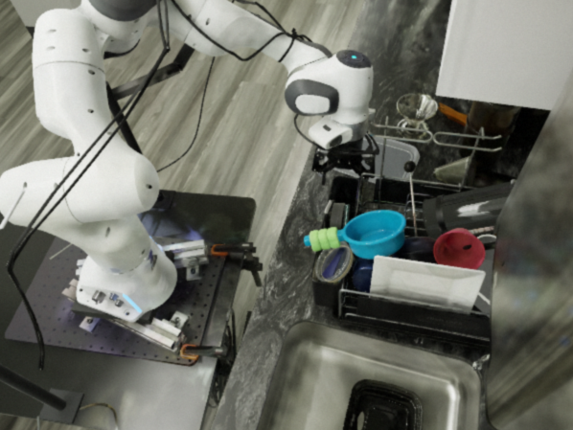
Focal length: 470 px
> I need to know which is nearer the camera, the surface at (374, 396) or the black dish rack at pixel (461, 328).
Between the surface at (374, 396) and the black dish rack at pixel (461, 328), the one that comes first in depth is the black dish rack at pixel (461, 328).
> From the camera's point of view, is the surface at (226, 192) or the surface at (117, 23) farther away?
Between the surface at (117, 23) and the surface at (226, 192), the object deeper in the scene is the surface at (226, 192).
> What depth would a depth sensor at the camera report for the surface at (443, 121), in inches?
The distance between the lens and the surface at (443, 121) is 51.8 in.
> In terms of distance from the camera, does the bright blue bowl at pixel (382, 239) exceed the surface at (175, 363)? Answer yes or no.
No.
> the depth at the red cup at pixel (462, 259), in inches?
The red cup at pixel (462, 259) is at a depth of 33.3 in.
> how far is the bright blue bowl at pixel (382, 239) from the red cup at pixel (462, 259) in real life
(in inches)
The straight-line distance between the red cup at pixel (462, 259) and the bright blue bowl at pixel (382, 239) is 6.2 in.
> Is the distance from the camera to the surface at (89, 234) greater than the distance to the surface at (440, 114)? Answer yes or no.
No.
